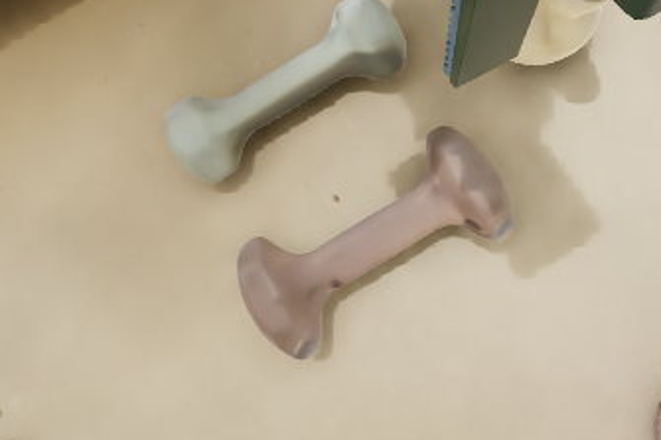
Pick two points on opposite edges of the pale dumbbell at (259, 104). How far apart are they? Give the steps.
Real size ~ 15.4 cm
Opposite edges: (175, 156), (396, 20)
Size in the image = sqrt((396 - 175)**2 + (156 - 20)**2) = 259 px
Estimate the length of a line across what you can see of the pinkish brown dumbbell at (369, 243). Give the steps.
Real size ~ 15.1 cm
Opposite edges: (250, 316), (494, 168)
Size in the image = sqrt((494 - 250)**2 + (316 - 168)**2) = 285 px
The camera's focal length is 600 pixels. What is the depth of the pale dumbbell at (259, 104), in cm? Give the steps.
Distance from the camera = focal length * real size / size in the image = 600 * 15.4 / 259 = 35.7 cm
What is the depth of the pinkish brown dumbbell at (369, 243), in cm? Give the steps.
Distance from the camera = focal length * real size / size in the image = 600 * 15.1 / 285 = 31.8 cm
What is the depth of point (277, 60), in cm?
41.8
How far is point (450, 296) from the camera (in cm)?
37.4
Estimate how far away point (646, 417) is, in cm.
34.8
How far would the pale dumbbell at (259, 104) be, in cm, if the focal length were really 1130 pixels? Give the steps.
Distance from the camera = focal length * real size / size in the image = 1130 * 15.4 / 259 = 67.2 cm
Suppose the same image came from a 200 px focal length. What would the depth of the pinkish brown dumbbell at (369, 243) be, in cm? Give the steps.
Distance from the camera = focal length * real size / size in the image = 200 * 15.1 / 285 = 10.6 cm
